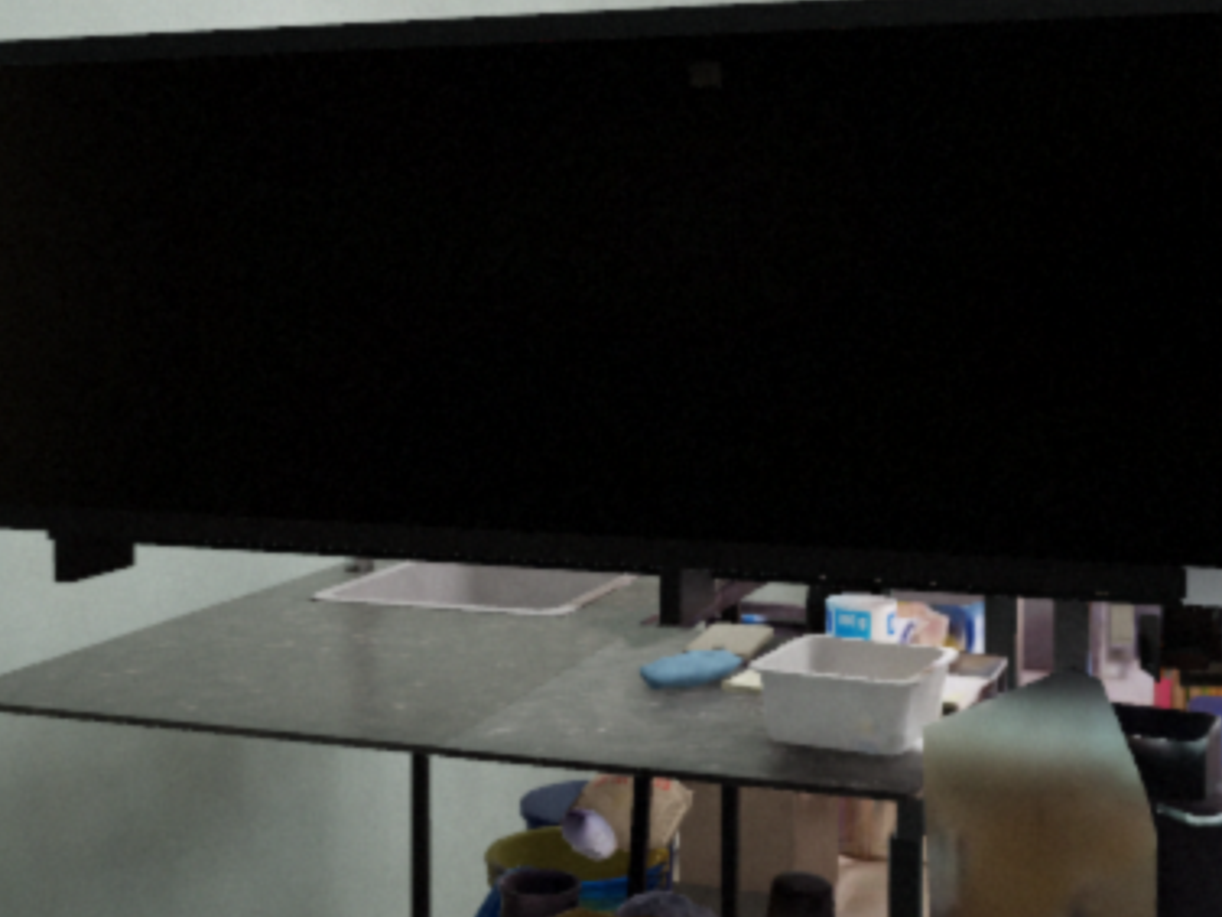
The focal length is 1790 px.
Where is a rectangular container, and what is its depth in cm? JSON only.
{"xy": [840, 697], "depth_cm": 162.9}
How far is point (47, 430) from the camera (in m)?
1.78
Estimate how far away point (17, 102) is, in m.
1.78
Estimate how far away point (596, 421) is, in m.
1.59
